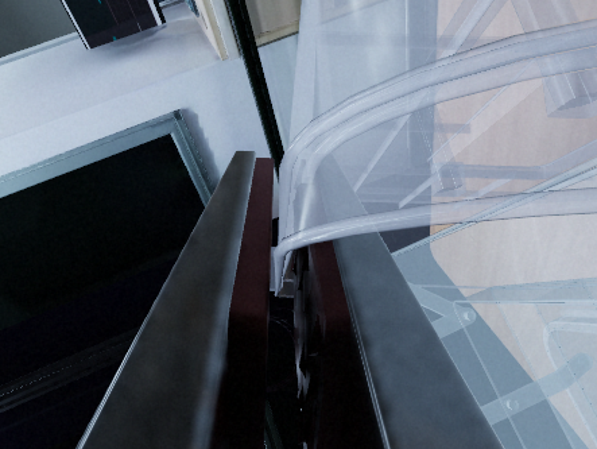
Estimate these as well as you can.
the surface at 86,178 range from camera:
1.45 m
camera range to the surface at 472,402:
0.03 m
which farther the surface at 30,244 or the surface at 289,337:
the surface at 289,337
depth at the surface at 120,148:
1.41 m
lens-to-surface at 189,279 distance:
0.04 m
real distance the surface at 30,244 to the surface at 86,178:
0.35 m
the surface at 33,409 distance from viewpoint:
1.63 m
